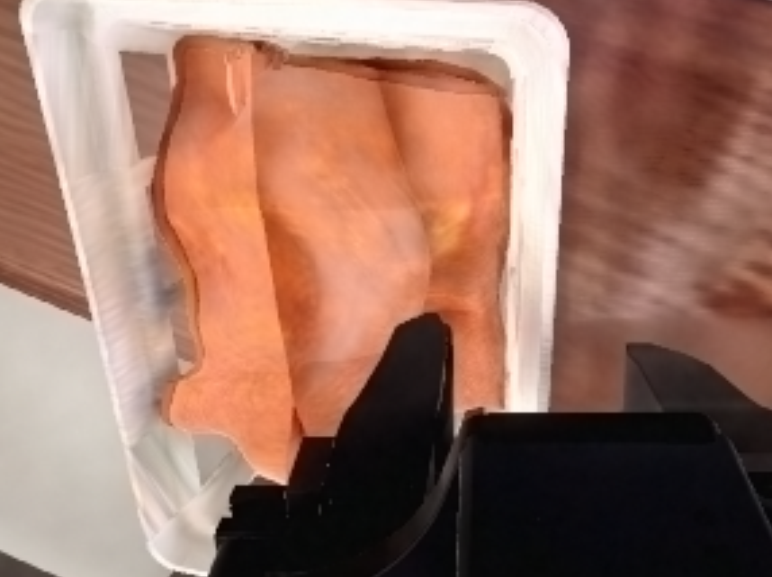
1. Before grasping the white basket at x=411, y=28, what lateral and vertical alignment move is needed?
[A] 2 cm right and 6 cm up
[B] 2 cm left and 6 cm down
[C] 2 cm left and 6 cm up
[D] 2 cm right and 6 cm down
C
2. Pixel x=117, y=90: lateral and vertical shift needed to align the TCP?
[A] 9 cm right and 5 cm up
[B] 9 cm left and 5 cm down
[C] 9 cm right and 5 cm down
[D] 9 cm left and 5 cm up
D
